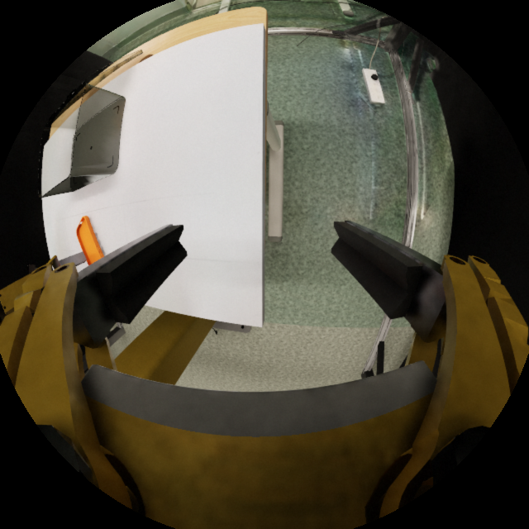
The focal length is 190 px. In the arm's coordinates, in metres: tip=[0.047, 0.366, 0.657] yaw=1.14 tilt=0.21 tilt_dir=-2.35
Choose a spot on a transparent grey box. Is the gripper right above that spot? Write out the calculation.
Transparent grey box: at (84, 167)
Where the gripper would land: (292, 204)
Error right in the picture: about -0.273 m
Error up in the picture: about 0.106 m
Picture right, in the arm's axes = (cos(yaw), sin(yaw)) = (cos(1.14), sin(1.14)) = (0.418, 0.909)
Picture up, in the arm's axes = (-sin(yaw), cos(yaw)) = (-0.909, 0.418)
Move = error right * picture right + error up * picture up = -0.273 * (0.418, 0.909) + 0.106 * (-0.909, 0.418) = (-0.210, -0.204) m
Target = tip + move = (0.047, 0.366) + (-0.210, -0.204) = (-0.163, 0.162) m
Length of the move = sqrt((-0.210)^2 + (-0.204)^2) = 0.293 m
Lined up (within 0.02 m)? 0.293 >= 0.02, so no
